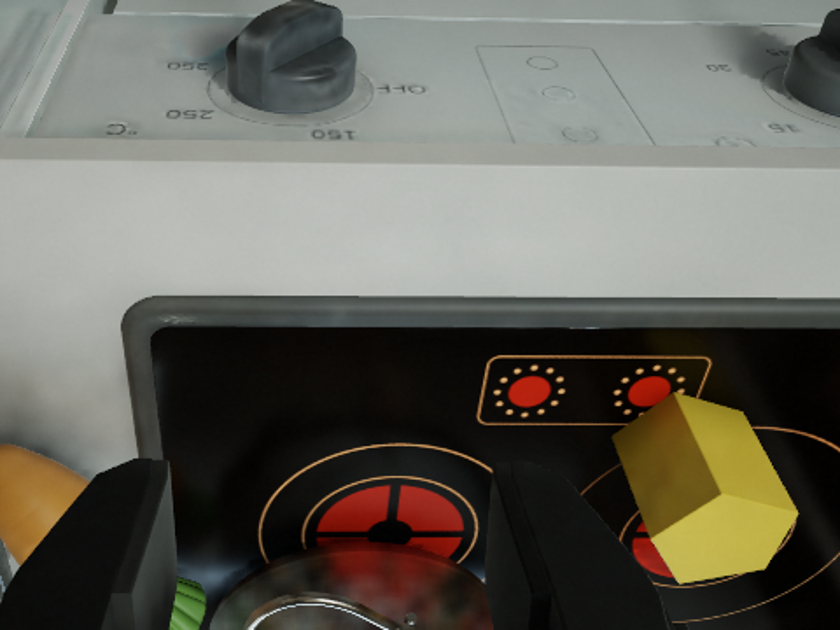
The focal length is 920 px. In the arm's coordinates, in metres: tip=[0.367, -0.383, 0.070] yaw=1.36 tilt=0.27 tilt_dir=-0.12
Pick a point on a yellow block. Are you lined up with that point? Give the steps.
Yellow block: pixel (716, 527)
Spot straight below the gripper: (315, 194)
Error right in the image ≈ 0.111 m
Error up in the image ≈ -0.084 m
Image right, in the arm's axes = (cos(yaw), sin(yaw)) = (cos(1.36), sin(1.36)) = (0.209, 0.978)
Image up, in the arm's axes = (-sin(yaw), cos(yaw)) = (-0.978, 0.209)
Move = error right × image right + error up × image up = 0.111 × (0.209, 0.978) + (-0.084) × (-0.978, 0.209) = (0.105, 0.091) m
Target = tip + move = (0.367, -0.383) + (0.105, 0.091) = (0.472, -0.292) m
Distance to move = √(0.105² + 0.091²) = 0.139 m
Lined up (within 0.02 m)? 0.139 ≥ 0.02, so no
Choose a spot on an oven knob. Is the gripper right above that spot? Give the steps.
Oven knob: pixel (312, 69)
Spot straight below the gripper: (315, 194)
Error right in the image ≈ 0.000 m
Error up in the image ≈ 0.012 m
Image right, in the arm's axes = (cos(yaw), sin(yaw)) = (cos(1.36), sin(1.36)) = (0.209, 0.978)
Image up, in the arm's axes = (-sin(yaw), cos(yaw)) = (-0.978, 0.209)
Move = error right × image right + error up × image up = 0.000 × (0.209, 0.978) + 0.012 × (-0.978, 0.209) = (-0.012, 0.003) m
Target = tip + move = (0.367, -0.383) + (-0.012, 0.003) = (0.355, -0.380) m
Distance to move = √((-0.012)² + 0.003²) = 0.012 m
Lined up (within 0.02 m)? 0.012 < 0.02, so yes
